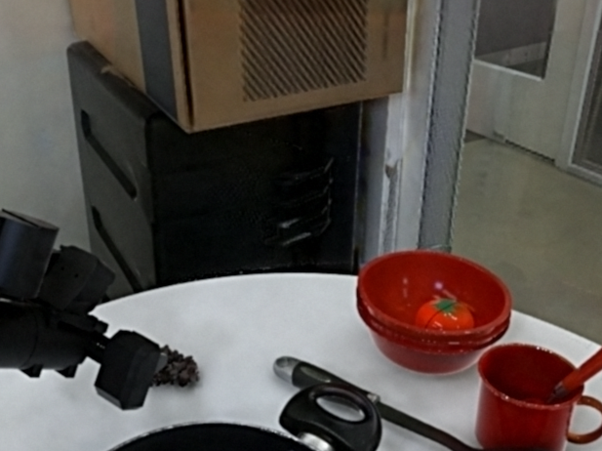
[INFO] farther from lens, the red bowl at pixel (409, 280) or point (205, 241): point (205, 241)
[INFO] farther from lens, point (340, 381) or point (222, 432): point (340, 381)
[INFO] farther from lens, point (275, 160) or point (29, 323): point (275, 160)
[INFO] farther from lens, point (371, 284) or point (123, 138): point (123, 138)
